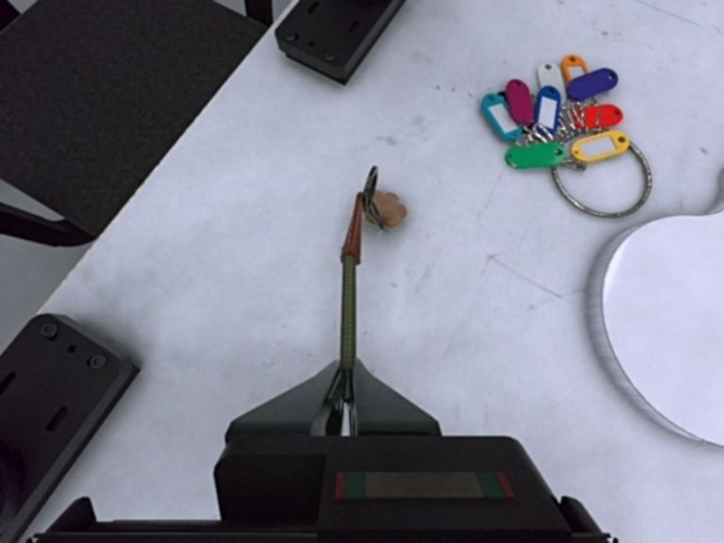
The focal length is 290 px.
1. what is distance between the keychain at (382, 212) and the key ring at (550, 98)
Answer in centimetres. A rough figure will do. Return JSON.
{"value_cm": 19}
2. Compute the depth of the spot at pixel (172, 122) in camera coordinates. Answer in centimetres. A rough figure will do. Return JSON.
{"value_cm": 47}
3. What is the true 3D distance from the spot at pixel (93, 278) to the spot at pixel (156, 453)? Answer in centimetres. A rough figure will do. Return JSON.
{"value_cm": 13}
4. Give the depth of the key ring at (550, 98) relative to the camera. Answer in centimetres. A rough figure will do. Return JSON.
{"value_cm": 26}
